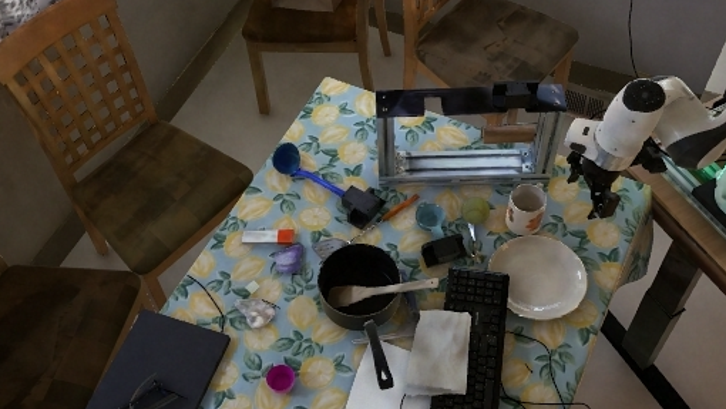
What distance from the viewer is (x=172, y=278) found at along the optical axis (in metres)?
2.777

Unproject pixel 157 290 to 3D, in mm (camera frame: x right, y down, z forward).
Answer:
(-620, 257, 2410)

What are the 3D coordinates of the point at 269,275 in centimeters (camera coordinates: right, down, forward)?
(-22.0, 16.7, 189.1)

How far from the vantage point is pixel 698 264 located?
78.01 inches

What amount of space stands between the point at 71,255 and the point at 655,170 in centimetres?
206.7

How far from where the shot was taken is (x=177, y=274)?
2.786 metres

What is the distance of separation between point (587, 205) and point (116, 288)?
4.208 feet

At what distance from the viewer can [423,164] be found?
2.012 metres

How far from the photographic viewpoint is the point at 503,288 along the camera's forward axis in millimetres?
1800

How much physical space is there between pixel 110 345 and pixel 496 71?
146.8cm

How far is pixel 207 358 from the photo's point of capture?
5.751 feet

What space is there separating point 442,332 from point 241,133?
1648 millimetres

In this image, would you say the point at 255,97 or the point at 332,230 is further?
the point at 255,97

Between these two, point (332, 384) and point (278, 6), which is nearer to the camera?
point (332, 384)

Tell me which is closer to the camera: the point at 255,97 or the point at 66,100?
the point at 66,100

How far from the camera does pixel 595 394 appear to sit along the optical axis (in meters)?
2.485

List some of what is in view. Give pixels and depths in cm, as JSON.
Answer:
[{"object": "white floral mug", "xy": [530, 203], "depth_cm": 194.4}, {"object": "black laptop", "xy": [158, 347], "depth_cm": 177.3}, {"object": "chair", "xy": [275, 37], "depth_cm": 282.9}, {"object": "black pot", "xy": [373, 271], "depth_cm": 188.3}]

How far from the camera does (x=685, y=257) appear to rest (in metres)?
2.029
